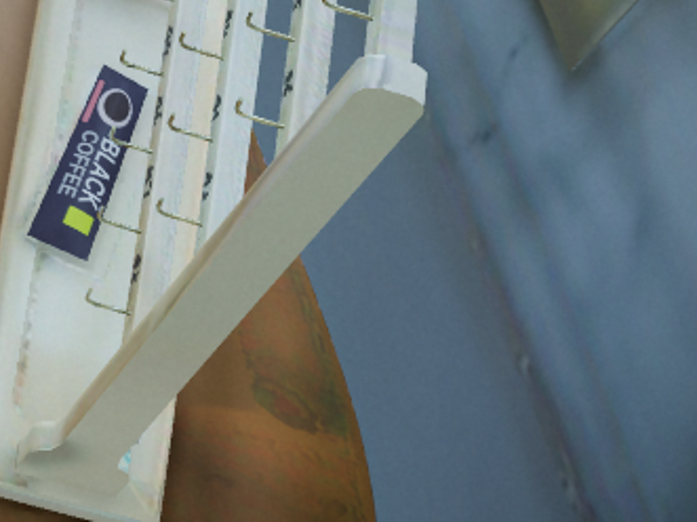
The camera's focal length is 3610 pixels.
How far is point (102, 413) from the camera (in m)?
1.518
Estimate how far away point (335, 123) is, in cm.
130.0
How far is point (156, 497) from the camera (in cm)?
159.5
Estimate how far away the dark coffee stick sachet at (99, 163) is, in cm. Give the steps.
Real size ~ 2.6 cm
Opposite edges: (65, 149), (118, 172)
Size in pixels = sqrt((118 - 65)**2 + (172 - 149)**2) = 58 px
Distance = focal length * real size / size in pixels = 3610 * 2.6 / 58 = 161.8 cm
